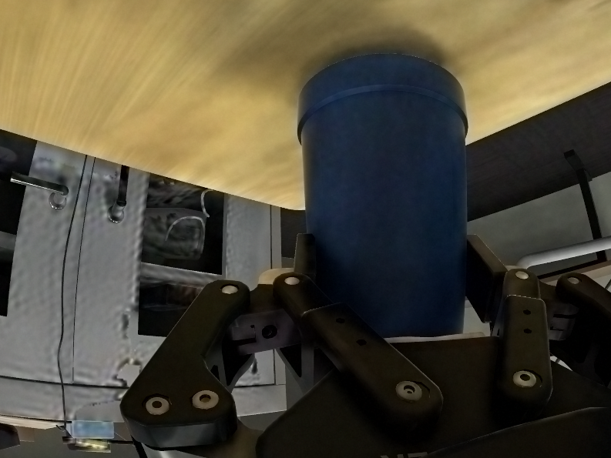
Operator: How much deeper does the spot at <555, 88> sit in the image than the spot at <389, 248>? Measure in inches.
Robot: approximately 2.3 inches
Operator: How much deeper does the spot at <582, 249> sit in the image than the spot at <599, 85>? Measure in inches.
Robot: approximately 9.0 inches
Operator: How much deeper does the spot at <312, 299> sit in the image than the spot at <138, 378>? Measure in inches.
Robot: approximately 1.3 inches
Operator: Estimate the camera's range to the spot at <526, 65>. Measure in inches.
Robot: approximately 6.9 inches
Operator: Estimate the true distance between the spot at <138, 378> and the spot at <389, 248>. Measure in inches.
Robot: approximately 3.6 inches
